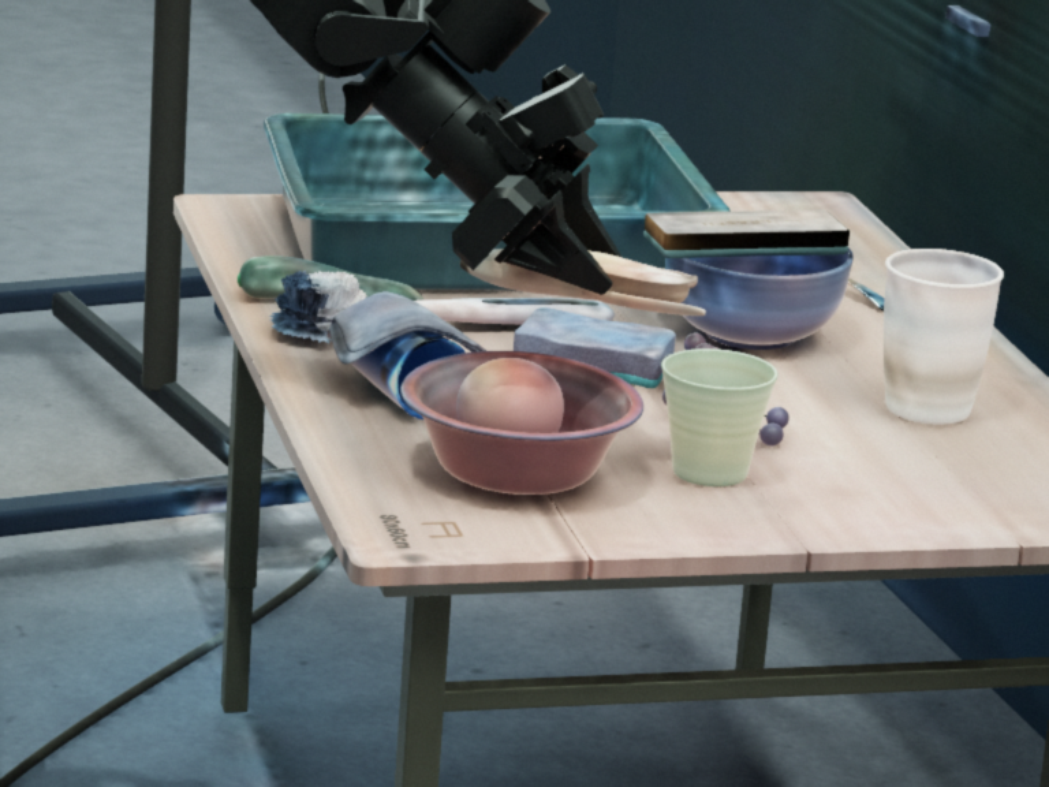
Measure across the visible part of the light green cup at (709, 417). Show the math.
Real size ~ 6.5 cm
Edges: (668, 417), (763, 417)
Apparent size = 763 - 668 = 95 px
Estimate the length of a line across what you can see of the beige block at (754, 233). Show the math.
Real size ~ 15.7 cm
Edges: (643, 235), (849, 232)
Apparent size = sqrt((849 - 643)**2 + (235 - 232)**2) = 206 px
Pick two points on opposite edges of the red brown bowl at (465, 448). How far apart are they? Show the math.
Real size ~ 14.0 cm
Edges: (425, 422), (635, 422)
Apparent size = 635 - 425 = 210 px
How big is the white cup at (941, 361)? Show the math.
Real size ~ 13.1 cm
Edges: (939, 424), (945, 250)
Apparent size = sqrt((945 - 939)**2 + (424 - 250)**2) = 174 px
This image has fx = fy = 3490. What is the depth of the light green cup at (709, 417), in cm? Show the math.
Depth = focal length * real size / apparent size = 3490 * 6.5 / 95 = 238.8 cm
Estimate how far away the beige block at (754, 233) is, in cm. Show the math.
Depth = focal length * real size / apparent size = 3490 * 15.7 / 206 = 266.0 cm
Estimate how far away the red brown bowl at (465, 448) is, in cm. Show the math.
Depth = focal length * real size / apparent size = 3490 * 14.0 / 210 = 232.7 cm
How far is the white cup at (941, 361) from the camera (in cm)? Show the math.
Depth = focal length * real size / apparent size = 3490 * 13.1 / 174 = 262.8 cm
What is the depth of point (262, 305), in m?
2.672
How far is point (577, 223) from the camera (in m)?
2.385
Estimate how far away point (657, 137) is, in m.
2.933
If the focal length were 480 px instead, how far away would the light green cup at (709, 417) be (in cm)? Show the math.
Depth = focal length * real size / apparent size = 480 * 6.5 / 95 = 32.8 cm
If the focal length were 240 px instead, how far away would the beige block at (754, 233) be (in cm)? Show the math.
Depth = focal length * real size / apparent size = 240 * 15.7 / 206 = 18.3 cm
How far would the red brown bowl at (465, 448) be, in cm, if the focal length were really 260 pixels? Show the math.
Depth = focal length * real size / apparent size = 260 * 14.0 / 210 = 17.3 cm
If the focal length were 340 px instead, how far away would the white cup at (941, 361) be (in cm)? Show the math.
Depth = focal length * real size / apparent size = 340 * 13.1 / 174 = 25.6 cm
